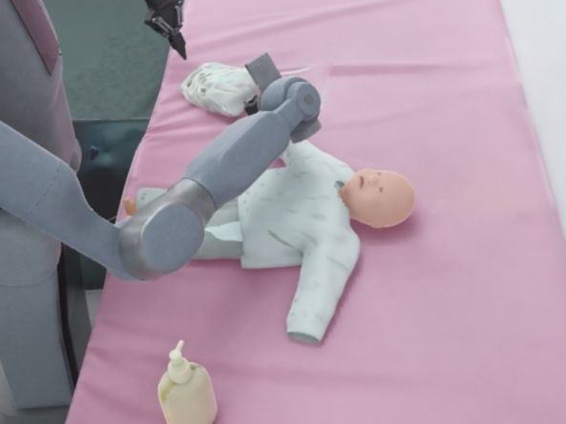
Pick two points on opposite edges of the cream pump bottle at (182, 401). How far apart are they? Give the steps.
Real size ≈ 7.2 cm
Edges: (161, 408), (213, 391)
Apparent size = sqrt((213 - 161)^2 + (408 - 391)^2) = 55 px
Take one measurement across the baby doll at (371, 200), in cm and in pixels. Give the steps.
Real size ≈ 11.6 cm
Edges: (350, 210), (409, 183)
Apparent size = sqrt((409 - 350)^2 + (210 - 183)^2) = 65 px
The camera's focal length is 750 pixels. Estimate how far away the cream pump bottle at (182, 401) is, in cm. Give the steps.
Depth = focal length * real size / apparent size = 750 * 7.2 / 55 = 98.2 cm
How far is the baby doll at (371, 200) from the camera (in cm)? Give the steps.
Depth = focal length * real size / apparent size = 750 * 11.6 / 65 = 133.8 cm
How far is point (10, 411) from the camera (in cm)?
151.8
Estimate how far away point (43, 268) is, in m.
1.171
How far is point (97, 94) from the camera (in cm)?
280.5
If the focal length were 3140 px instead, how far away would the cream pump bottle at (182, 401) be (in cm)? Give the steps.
Depth = focal length * real size / apparent size = 3140 * 7.2 / 55 = 411.1 cm
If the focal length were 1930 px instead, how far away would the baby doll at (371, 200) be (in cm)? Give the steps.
Depth = focal length * real size / apparent size = 1930 * 11.6 / 65 = 344.4 cm
